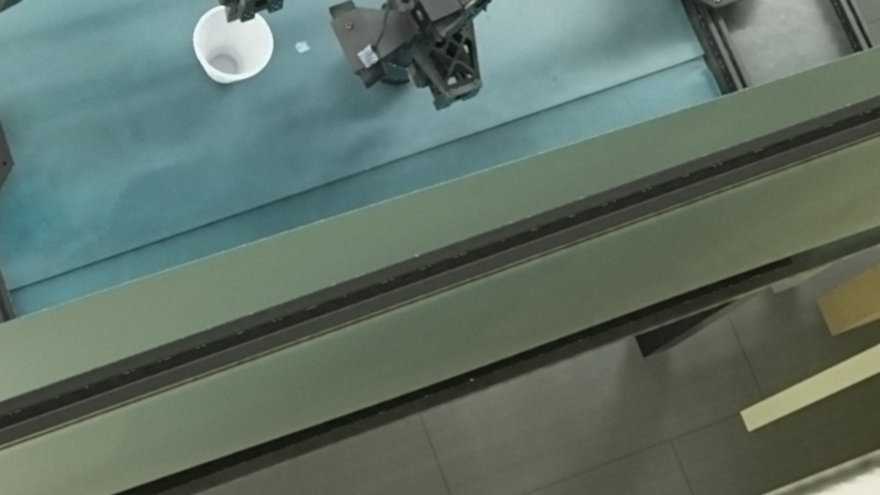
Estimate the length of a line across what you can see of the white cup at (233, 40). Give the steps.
Actual span: about 8.1 cm
Opposite edges: (199, 58), (267, 24)
Span in pixels = sqrt((267 - 199)^2 + (58 - 24)^2) = 76 px
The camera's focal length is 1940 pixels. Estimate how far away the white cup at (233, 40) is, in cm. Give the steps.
Distance = focal length * actual span / span in pixels = 1940 * 8.1 / 76 = 206.8 cm
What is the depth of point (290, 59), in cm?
208.8
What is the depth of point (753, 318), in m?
2.89
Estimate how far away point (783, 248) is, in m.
1.92
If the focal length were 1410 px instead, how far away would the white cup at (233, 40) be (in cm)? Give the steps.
Distance = focal length * actual span / span in pixels = 1410 * 8.1 / 76 = 150.3 cm
